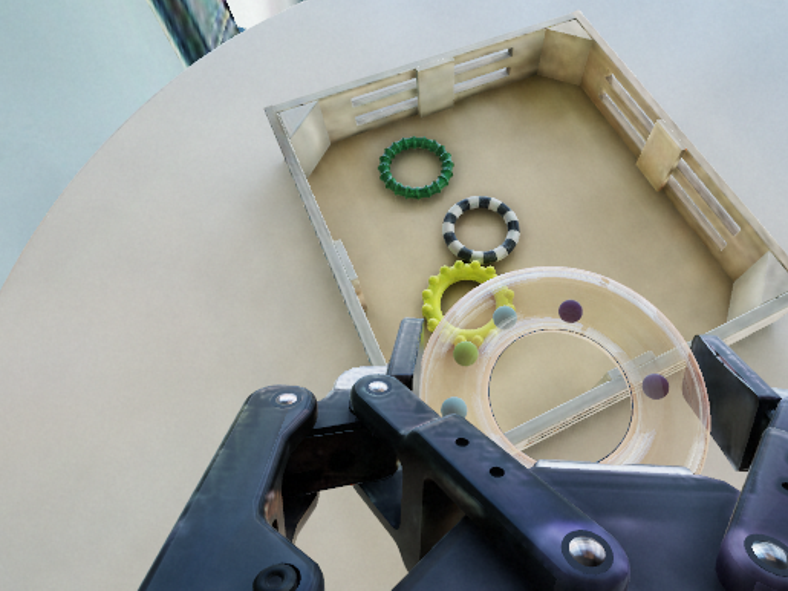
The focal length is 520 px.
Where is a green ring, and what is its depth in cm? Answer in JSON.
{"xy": [389, 184], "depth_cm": 42.0}
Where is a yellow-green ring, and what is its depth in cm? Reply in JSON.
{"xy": [475, 273], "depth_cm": 38.3}
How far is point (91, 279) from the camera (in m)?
0.388
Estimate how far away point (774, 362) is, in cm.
37.4
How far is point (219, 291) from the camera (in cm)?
38.7
